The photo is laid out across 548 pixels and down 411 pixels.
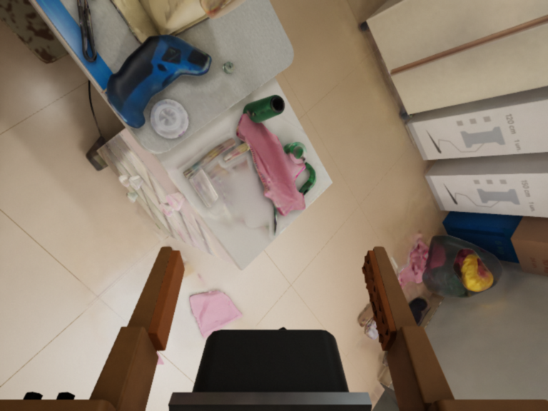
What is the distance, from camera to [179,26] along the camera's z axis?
607 mm

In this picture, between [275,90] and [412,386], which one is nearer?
[412,386]

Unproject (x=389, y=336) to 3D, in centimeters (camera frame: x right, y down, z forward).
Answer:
(3.7, 4.2, 11.0)

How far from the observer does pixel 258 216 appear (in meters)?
0.78

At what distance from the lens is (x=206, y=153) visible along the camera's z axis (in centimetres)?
70.1

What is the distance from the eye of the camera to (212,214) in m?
0.72

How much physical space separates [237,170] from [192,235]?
28.4cm

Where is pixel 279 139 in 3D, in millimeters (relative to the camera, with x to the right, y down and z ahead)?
(12, -153, 802)

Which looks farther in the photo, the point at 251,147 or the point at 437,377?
the point at 251,147

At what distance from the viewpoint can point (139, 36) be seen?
1.928ft

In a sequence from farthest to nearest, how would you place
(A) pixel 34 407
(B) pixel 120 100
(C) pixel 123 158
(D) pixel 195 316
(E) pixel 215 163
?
(D) pixel 195 316
(C) pixel 123 158
(E) pixel 215 163
(B) pixel 120 100
(A) pixel 34 407

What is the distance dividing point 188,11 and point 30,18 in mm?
824

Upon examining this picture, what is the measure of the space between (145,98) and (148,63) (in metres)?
0.06

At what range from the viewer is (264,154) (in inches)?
29.67

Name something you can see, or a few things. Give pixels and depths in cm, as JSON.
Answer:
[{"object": "crumpled pink fabric", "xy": [280, 168], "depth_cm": 78.0}, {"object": "round whitish disc", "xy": [176, 123], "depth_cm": 62.3}, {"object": "long thin brownish bar", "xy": [225, 145], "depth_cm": 71.7}]

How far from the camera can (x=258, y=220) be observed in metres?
0.78

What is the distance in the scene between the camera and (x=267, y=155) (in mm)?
758

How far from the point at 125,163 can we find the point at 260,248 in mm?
460
